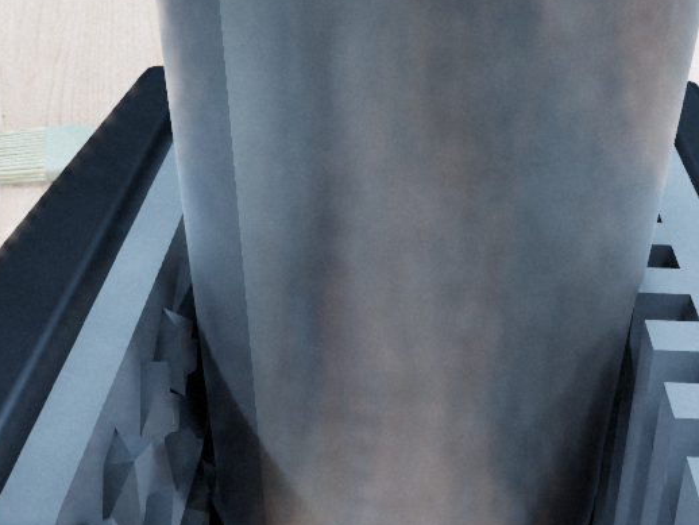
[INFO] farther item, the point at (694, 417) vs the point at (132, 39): The point at (132, 39)
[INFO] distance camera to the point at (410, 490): 2 inches
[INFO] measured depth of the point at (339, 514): 2 inches
